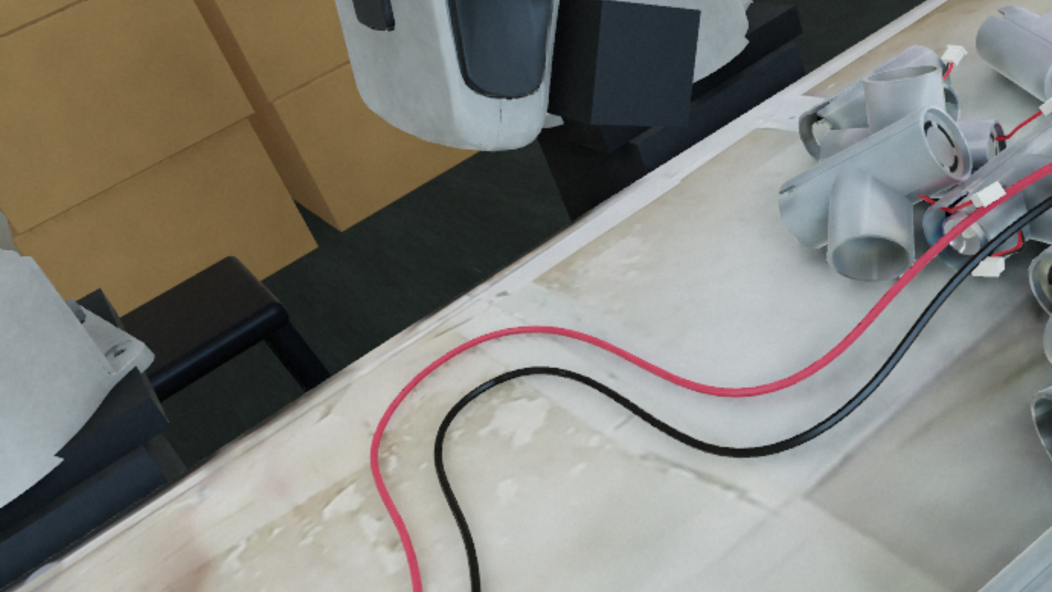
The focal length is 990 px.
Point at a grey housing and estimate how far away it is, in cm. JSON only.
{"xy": [898, 168], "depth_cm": 38.2}
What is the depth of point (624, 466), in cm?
35.9
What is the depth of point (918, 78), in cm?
41.4
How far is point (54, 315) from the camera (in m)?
0.50
